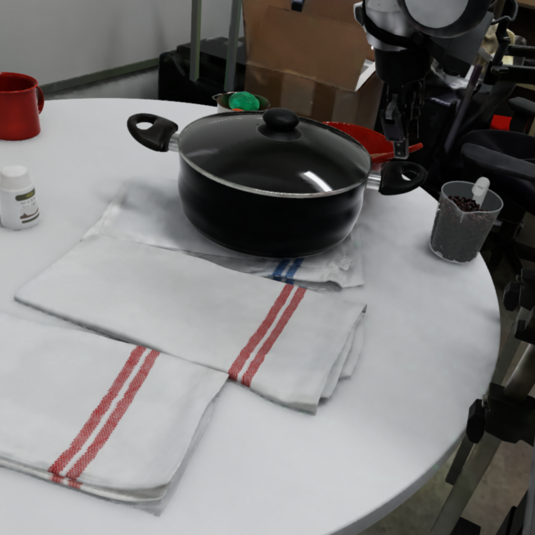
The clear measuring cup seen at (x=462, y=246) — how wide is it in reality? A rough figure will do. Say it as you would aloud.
Seven centimetres.
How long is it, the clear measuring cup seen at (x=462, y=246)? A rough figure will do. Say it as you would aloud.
Eleven centimetres.
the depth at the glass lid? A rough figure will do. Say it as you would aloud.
Sixty-seven centimetres.
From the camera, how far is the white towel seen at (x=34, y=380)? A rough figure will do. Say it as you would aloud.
Forty-nine centimetres.
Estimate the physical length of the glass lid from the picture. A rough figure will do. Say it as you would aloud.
Twenty-four centimetres.
